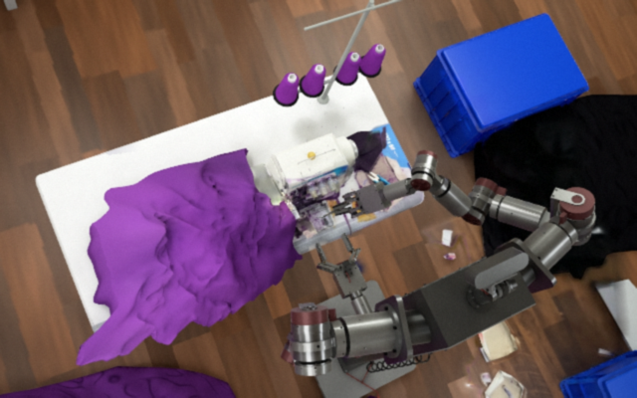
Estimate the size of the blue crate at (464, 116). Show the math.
True size ~ 70.4 cm
Opposite edges: (428, 113), (566, 46)
Size in the image = sqrt((566 - 428)**2 + (113 - 46)**2) = 153 px
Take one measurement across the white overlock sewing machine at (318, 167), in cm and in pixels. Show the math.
True size ~ 28.7 cm
Opposite edges: (275, 187), (354, 152)
Size in the image = sqrt((354 - 275)**2 + (187 - 152)**2) = 86 px
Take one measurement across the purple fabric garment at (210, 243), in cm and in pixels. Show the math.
True size ~ 61.7 cm
Opposite edges: (96, 275), (295, 221)
Size in the image = sqrt((295 - 96)**2 + (275 - 221)**2) = 206 px
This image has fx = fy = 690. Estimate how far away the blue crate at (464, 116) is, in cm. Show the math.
Depth = focal length * true size / size in the image = 690 * 70.4 / 153 = 317.5 cm
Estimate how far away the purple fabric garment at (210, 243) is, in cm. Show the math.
Depth = focal length * true size / size in the image = 690 * 61.7 / 206 = 206.7 cm
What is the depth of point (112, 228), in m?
2.028
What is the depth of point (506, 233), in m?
3.193
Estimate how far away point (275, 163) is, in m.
2.106
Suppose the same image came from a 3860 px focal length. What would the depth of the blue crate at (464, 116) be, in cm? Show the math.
Depth = focal length * true size / size in the image = 3860 * 70.4 / 153 = 1776.1 cm
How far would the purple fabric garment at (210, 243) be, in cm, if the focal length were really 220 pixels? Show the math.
Depth = focal length * true size / size in the image = 220 * 61.7 / 206 = 65.9 cm
